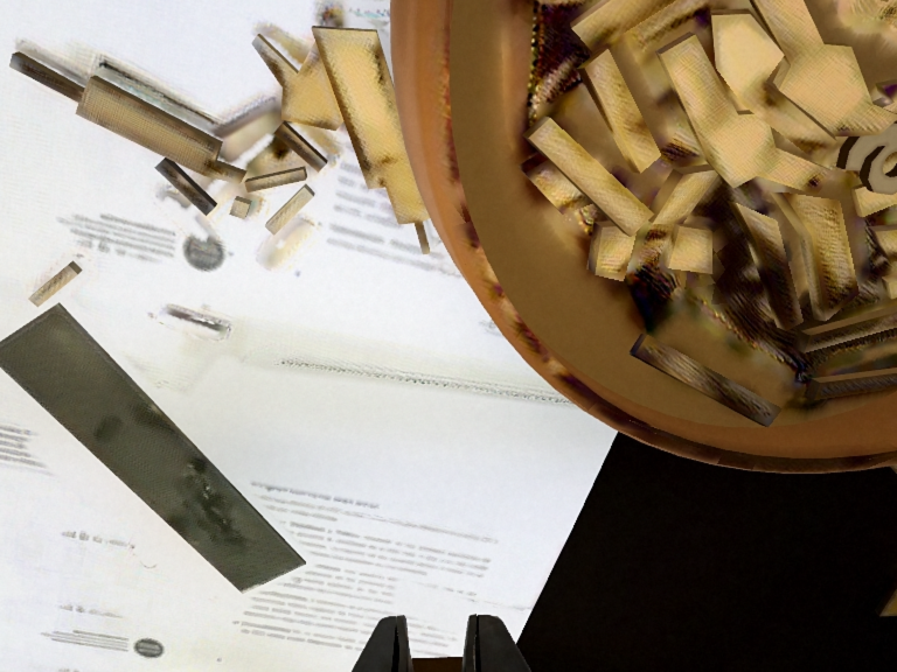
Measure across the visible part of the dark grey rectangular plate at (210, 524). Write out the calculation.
True size ≈ 9.8 cm
Opposite edges: (21, 326), (274, 579)
Size in pixels = √((274 - 21)² + (579 - 326)²) = 358 px
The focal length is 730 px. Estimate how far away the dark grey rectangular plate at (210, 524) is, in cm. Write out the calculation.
Depth = focal length × true size / size in pixels = 730 × 9.8 / 358 = 20.0 cm
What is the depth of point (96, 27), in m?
0.142
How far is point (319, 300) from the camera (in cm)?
17.2
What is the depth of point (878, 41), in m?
0.129
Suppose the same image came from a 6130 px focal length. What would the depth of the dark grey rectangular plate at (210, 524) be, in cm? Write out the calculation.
Depth = focal length × true size / size in pixels = 6130 × 9.8 / 358 = 167.8 cm
